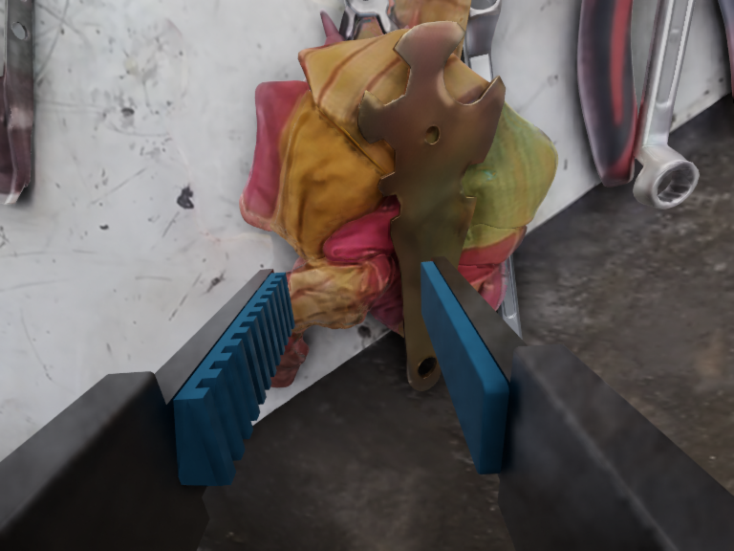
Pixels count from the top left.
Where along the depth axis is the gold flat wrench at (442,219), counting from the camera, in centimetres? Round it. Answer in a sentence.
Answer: The gold flat wrench at (442,219) sits 13 cm from the camera.
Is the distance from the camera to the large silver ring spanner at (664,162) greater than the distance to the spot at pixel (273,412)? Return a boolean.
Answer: false
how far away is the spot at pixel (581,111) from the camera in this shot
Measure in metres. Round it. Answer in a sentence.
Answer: The distance between the lens and the spot at pixel (581,111) is 0.15 m.
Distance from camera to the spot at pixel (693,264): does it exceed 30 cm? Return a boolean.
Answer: false
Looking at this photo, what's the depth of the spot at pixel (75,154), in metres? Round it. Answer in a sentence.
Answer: In camera coordinates, the spot at pixel (75,154) has a depth of 0.17 m.
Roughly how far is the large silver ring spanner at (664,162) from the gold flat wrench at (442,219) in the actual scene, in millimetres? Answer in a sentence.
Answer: The Euclidean distance from the large silver ring spanner at (664,162) to the gold flat wrench at (442,219) measures 89 mm.
